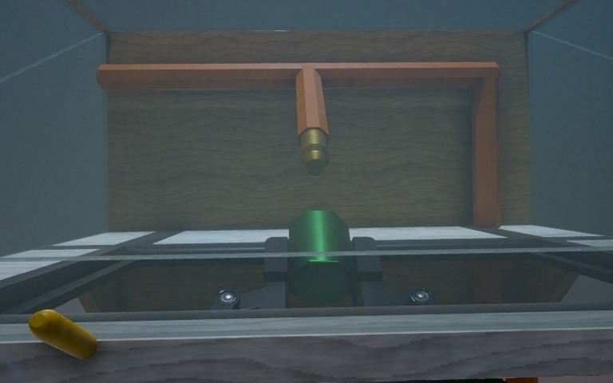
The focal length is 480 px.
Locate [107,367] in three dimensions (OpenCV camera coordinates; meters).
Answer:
(-0.032, 0.028, 0.078)

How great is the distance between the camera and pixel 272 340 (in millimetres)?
79

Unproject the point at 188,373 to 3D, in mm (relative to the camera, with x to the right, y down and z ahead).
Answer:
(-19, 30, 78)

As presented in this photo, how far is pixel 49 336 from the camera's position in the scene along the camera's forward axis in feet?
0.21

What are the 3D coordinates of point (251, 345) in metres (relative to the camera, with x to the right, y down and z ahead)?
(-0.009, 0.025, 0.079)

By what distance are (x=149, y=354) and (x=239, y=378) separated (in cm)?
1.5

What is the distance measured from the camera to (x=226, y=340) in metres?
0.08

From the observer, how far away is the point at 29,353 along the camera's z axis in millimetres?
77

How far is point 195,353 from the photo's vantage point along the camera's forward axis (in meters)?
0.08

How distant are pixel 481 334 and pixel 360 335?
0.066 feet

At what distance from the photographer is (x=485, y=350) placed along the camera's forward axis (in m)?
0.08

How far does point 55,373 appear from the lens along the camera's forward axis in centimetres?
7.8

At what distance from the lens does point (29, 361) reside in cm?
7.7

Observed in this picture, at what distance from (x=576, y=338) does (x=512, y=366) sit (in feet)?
0.04

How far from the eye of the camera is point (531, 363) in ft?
0.26

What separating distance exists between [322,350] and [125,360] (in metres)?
0.03
